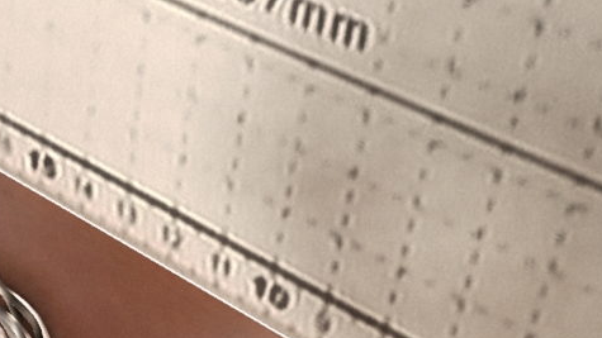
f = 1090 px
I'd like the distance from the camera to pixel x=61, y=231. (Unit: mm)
Somewhere near 263 mm.
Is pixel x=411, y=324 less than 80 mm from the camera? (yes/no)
no
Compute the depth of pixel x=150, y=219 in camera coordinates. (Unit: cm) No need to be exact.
18 cm from the camera.
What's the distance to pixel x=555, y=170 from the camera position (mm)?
The depth is 134 mm.
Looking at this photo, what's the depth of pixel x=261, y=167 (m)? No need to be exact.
It's about 0.16 m away.
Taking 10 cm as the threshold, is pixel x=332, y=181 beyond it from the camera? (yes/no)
yes
